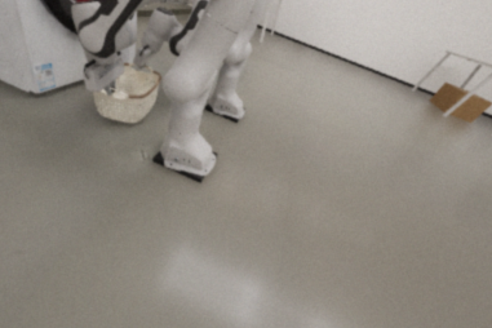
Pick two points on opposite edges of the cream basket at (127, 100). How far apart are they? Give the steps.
True size: about 32.4 cm
Edge pixels: (104, 117), (155, 71)
Size in pixels = sqrt((155 - 104)^2 + (117 - 71)^2) = 69 px
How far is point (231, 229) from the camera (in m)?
0.695
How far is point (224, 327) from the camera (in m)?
0.495
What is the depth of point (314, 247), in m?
0.732
